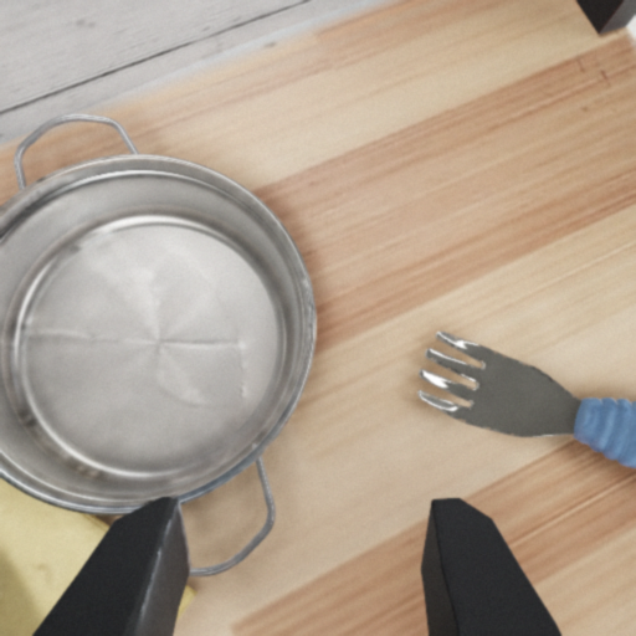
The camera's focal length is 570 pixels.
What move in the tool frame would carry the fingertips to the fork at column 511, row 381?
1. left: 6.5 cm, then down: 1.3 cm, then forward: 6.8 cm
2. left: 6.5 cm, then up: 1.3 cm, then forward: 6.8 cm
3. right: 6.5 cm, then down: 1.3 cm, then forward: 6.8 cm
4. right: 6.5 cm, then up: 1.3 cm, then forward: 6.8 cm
3
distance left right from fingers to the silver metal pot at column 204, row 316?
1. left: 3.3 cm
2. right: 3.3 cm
1
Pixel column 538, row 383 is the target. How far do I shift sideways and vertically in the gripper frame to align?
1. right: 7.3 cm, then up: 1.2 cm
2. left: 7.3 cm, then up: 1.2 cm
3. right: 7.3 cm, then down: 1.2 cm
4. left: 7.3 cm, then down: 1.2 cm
3
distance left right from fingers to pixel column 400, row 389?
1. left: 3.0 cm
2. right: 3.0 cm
2
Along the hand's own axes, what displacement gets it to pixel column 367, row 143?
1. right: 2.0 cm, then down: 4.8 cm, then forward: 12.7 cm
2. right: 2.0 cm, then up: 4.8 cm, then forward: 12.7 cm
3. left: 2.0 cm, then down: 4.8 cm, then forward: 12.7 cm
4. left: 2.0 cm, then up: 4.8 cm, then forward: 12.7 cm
2
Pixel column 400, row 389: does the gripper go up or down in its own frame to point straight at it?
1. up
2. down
2
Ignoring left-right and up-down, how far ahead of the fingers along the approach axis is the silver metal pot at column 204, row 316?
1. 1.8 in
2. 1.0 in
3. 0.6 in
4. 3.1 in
4
